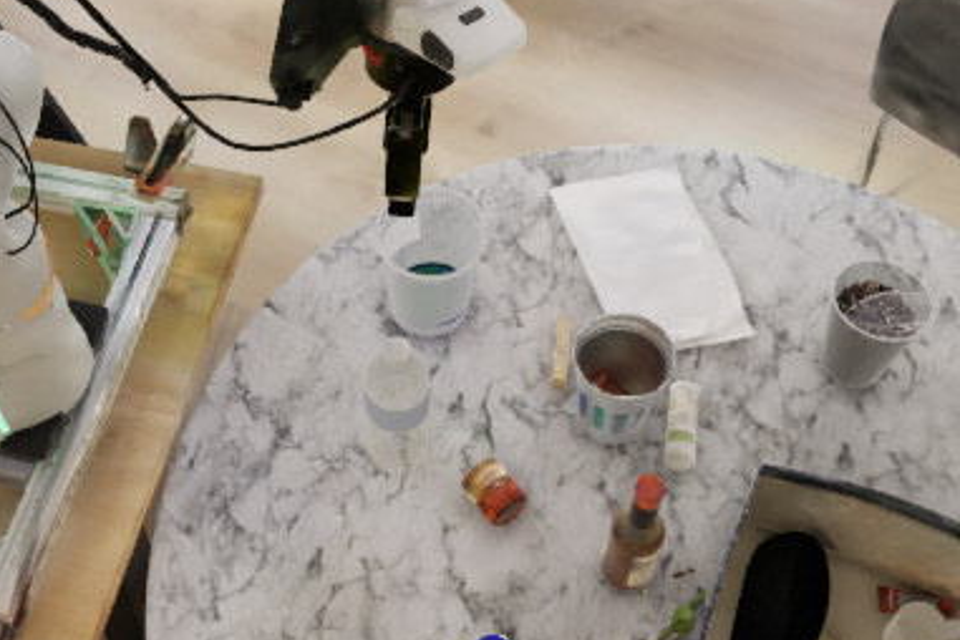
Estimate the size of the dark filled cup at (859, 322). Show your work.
Real span ≈ 12.9 cm
Opposite edges: (821, 361), (910, 272)
Apparent span = √((910 - 821)² + (361 - 272)²) = 126 px
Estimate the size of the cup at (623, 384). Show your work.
Real span ≈ 13.5 cm
Opposite edges: (623, 312), (623, 442)
Apparent span = 442 - 312 = 130 px
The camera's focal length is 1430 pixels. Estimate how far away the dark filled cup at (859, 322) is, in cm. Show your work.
Distance from the camera = focal length × real span / apparent span = 1430 × 12.9 / 126 = 146.4 cm
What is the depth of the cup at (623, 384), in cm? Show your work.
Distance from the camera = focal length × real span / apparent span = 1430 × 13.5 / 130 = 148.5 cm
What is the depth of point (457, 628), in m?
1.34
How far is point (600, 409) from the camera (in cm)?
138.8
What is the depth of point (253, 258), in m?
2.52
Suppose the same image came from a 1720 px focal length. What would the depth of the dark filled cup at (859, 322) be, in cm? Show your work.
Distance from the camera = focal length × real span / apparent span = 1720 × 12.9 / 126 = 176.1 cm
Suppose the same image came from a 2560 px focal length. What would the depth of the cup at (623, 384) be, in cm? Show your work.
Distance from the camera = focal length × real span / apparent span = 2560 × 13.5 / 130 = 265.8 cm
